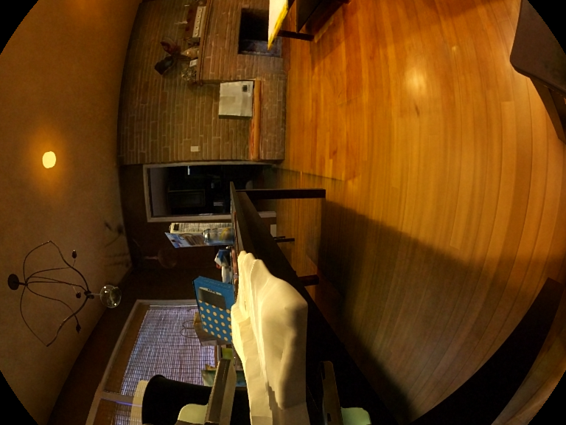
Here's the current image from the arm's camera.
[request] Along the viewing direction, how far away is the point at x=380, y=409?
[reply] The camera is 15.3 centimetres from the point at x=380, y=409.
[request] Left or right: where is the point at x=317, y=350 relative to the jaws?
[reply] Right, judging by the image.
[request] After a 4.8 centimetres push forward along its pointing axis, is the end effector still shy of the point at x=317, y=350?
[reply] Yep
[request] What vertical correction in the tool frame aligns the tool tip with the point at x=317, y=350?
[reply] The up/down offset of the point at x=317, y=350 from the tool axis, in the gripper frame, is 14.4 centimetres down.
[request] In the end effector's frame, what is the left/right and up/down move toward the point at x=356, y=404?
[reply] The in-plane displacement from the gripper axis to the point at x=356, y=404 amounts to 8.1 centimetres to the right and 13.6 centimetres down.
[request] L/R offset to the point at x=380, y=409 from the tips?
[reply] Around 10.6 centimetres to the right.
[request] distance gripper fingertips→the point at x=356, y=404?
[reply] It measures 16.0 centimetres.
